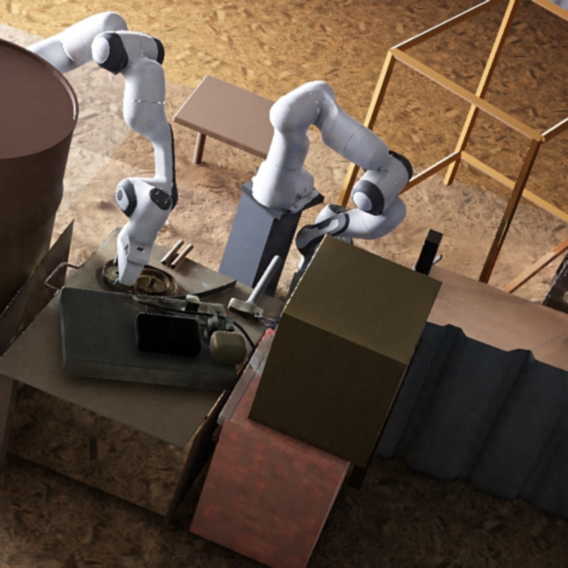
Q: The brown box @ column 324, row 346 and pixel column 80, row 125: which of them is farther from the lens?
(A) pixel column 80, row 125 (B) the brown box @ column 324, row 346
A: A
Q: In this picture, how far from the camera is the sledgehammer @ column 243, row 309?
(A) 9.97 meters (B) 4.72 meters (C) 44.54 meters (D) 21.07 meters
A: B
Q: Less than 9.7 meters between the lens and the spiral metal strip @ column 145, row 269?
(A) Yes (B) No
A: A
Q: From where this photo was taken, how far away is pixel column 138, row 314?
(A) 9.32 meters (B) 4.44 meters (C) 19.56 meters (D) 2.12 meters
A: B
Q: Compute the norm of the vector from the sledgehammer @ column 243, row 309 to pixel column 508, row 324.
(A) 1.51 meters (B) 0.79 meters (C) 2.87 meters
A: B
